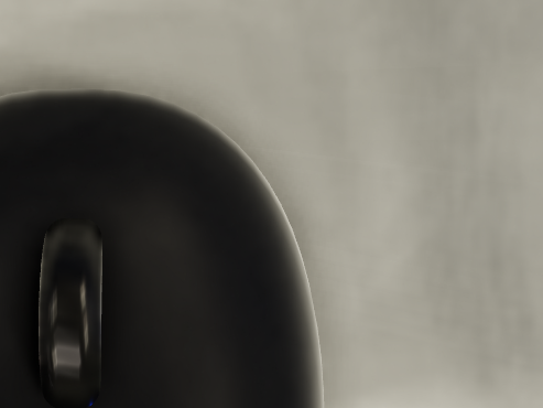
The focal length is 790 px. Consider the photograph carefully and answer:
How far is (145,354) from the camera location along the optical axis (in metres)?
0.080

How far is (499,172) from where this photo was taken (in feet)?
0.394

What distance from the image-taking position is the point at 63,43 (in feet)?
0.344

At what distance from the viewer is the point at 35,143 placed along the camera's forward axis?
83 millimetres

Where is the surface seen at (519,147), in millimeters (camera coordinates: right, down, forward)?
(35, -8, 119)

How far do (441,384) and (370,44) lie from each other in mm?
54

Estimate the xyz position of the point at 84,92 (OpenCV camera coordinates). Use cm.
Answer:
(-2.1, -1.3, 8.9)

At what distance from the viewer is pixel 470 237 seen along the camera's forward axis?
122 millimetres

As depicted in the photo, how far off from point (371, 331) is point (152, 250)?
52 millimetres

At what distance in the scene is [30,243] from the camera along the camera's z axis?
0.079 metres

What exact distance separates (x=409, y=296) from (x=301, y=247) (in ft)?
0.061

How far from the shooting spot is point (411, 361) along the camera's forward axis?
0.413 feet

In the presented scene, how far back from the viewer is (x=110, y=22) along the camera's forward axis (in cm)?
10.5

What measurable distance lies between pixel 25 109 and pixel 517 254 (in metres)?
0.076

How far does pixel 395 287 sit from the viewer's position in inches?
4.81

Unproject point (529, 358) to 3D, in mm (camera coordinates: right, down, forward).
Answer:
(40, 24, 129)
